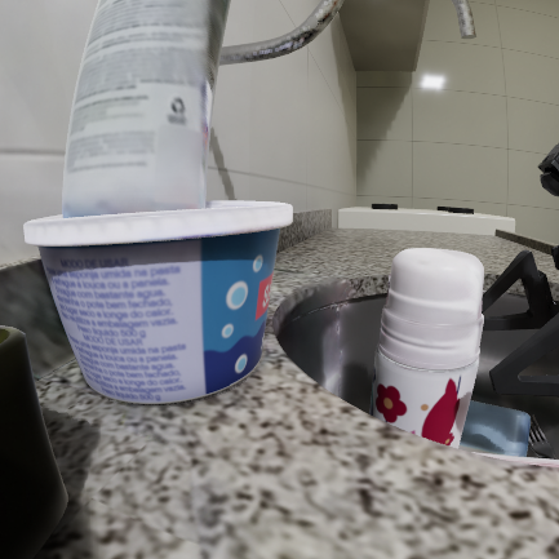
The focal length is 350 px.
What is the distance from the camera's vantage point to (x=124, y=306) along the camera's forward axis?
10.6 centimetres

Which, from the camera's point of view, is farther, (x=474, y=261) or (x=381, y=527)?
(x=474, y=261)

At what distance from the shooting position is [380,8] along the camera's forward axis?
3.320 feet

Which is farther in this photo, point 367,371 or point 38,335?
point 367,371

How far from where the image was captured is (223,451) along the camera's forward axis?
10.1 centimetres

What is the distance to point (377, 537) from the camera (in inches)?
2.53

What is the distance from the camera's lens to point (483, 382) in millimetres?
358

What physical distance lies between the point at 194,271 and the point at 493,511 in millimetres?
112

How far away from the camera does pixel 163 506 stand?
7.6 cm

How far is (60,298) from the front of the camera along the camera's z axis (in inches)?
4.48

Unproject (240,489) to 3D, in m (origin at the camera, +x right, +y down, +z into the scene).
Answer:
(-0.012, 0.057, 0.084)

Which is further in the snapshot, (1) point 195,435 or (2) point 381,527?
(1) point 195,435

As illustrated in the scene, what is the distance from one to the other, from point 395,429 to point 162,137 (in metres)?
0.13

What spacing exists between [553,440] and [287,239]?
1.504ft

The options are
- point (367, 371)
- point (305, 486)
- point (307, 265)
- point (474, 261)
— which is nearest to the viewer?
point (305, 486)

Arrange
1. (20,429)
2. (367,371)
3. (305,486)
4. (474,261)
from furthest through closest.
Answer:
1. (367,371)
2. (474,261)
3. (305,486)
4. (20,429)

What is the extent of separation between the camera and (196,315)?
11.6cm

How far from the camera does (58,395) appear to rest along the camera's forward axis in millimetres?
128

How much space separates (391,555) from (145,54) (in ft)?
0.55

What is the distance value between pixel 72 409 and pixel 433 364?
0.600 feet

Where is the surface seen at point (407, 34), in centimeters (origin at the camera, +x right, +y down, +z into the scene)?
(52.1, -107.8, 119.5)

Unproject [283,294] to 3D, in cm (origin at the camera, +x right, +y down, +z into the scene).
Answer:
(0.3, 1.2, 28.2)

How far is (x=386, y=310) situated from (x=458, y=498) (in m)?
0.14
